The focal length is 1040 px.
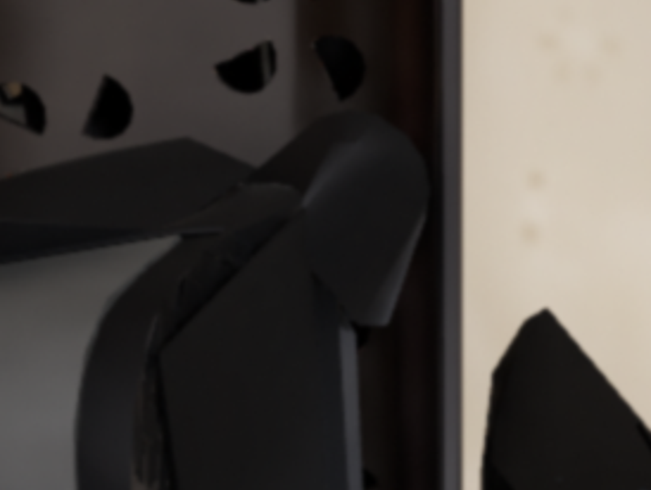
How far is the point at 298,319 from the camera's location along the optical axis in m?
0.065

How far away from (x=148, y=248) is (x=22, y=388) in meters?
0.011

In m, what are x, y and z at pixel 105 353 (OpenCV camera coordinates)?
(-0.010, 0.005, 0.052)

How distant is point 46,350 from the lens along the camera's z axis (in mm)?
52

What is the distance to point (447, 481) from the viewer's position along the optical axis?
74 millimetres

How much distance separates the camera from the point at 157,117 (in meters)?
0.104

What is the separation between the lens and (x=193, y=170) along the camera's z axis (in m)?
0.063

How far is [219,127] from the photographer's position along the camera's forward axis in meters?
0.103

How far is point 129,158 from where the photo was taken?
0.205 feet

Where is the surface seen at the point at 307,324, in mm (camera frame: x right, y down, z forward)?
(-1, 5, 66)

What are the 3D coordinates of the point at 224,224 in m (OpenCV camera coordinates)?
(-0.006, -0.001, 0.060)

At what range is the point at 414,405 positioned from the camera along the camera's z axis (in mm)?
105

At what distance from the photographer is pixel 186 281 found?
57 millimetres
